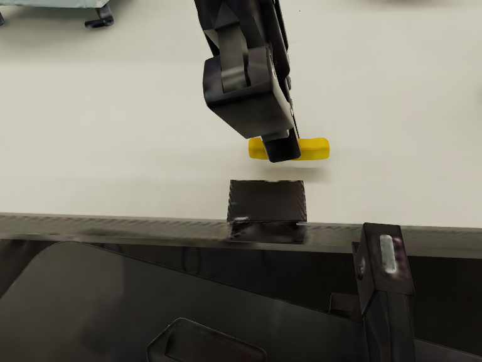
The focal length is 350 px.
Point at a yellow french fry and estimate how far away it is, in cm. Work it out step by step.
Location: (312, 149)
Endpoints: (309, 138), (310, 160)
Size in pixels = sqrt((310 - 309)^2 + (160 - 138)^2) = 22 px
Real size: about 1.4 cm
Depth = focal length * real size / size in pixels = 350 * 1.4 / 22 = 22.3 cm
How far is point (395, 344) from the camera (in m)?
0.120
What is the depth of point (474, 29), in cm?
37.3
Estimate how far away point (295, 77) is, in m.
0.328
